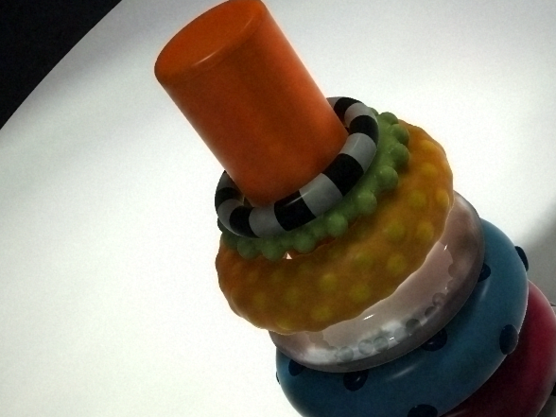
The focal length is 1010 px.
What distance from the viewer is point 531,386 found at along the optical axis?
33.5 cm

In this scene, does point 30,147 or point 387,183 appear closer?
point 387,183

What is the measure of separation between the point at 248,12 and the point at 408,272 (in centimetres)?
9.1

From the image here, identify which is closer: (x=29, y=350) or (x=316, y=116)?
(x=316, y=116)

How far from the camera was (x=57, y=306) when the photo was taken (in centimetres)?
65.1

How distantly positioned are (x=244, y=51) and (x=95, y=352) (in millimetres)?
338

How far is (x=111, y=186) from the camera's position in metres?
0.743

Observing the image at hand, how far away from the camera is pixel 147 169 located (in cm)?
73.0

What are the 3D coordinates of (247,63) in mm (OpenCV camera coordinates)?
(-9, -41, 288)

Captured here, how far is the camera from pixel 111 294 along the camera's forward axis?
624 mm

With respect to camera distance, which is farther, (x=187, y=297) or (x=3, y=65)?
(x=3, y=65)

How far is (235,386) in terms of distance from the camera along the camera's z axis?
48.9 centimetres

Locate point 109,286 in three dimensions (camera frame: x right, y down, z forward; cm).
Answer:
(-10.6, 4.9, 63.3)

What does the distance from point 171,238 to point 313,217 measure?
0.342 meters

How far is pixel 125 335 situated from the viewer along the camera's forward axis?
580 mm

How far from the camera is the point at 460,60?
599mm

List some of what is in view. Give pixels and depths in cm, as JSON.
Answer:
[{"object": "striped ring", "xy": [289, 208], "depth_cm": 29.9}, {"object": "light green ring", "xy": [375, 182], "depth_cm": 30.4}, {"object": "orange rod", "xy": [237, 78], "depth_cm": 28.8}]

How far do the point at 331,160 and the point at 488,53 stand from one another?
0.307m
